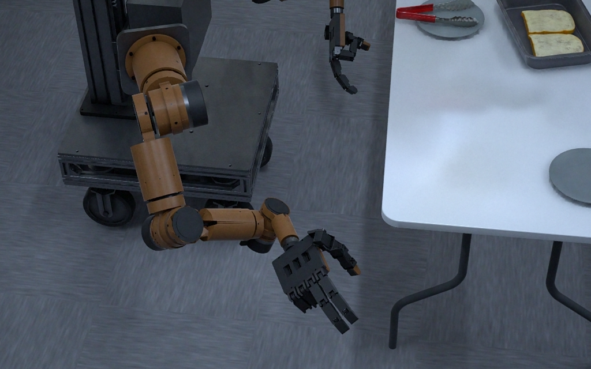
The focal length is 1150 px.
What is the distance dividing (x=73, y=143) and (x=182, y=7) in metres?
0.623

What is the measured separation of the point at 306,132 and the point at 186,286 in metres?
0.834

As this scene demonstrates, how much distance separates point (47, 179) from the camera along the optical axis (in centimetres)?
402.9

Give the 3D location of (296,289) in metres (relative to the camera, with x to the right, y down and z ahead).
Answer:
(0.002, 0.262, 2.879)

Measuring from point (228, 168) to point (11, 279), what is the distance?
825 mm

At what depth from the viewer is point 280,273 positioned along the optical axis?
2.927m

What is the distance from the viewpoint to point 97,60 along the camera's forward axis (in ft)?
11.625

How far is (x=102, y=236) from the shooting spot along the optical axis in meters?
3.822

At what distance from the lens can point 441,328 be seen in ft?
11.515

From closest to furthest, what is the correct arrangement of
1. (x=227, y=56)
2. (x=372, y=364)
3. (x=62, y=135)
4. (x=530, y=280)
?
1. (x=372, y=364)
2. (x=530, y=280)
3. (x=62, y=135)
4. (x=227, y=56)

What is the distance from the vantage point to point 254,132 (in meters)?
3.576

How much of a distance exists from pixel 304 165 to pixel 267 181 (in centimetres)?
15.2

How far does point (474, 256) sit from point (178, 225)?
1.197 m

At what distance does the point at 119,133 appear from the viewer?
11.757 ft

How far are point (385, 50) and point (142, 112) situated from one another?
70.52 inches

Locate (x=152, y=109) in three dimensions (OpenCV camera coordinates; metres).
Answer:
(-0.384, -0.200, 3.078)

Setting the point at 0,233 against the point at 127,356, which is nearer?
the point at 127,356

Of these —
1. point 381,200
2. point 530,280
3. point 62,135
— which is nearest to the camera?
point 530,280

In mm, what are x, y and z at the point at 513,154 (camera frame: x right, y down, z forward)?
(565, -78, 2976)

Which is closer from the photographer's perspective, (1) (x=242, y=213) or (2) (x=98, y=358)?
(1) (x=242, y=213)

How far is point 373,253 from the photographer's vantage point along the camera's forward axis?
3.743 metres

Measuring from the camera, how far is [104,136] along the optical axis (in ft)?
11.722

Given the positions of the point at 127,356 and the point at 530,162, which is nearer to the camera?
the point at 530,162
